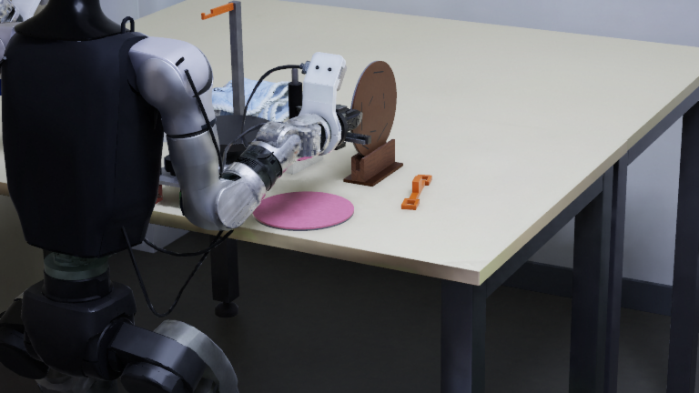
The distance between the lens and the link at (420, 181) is 2.34 m.
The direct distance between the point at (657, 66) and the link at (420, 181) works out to 0.81 m.
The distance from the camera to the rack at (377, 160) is 2.42 m.
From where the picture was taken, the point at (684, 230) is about 3.16 m away.
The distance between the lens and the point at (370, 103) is 2.39 m.
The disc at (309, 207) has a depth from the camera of 2.29 m.
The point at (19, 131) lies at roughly 2.06 m from the camera.
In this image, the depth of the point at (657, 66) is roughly 2.97 m.
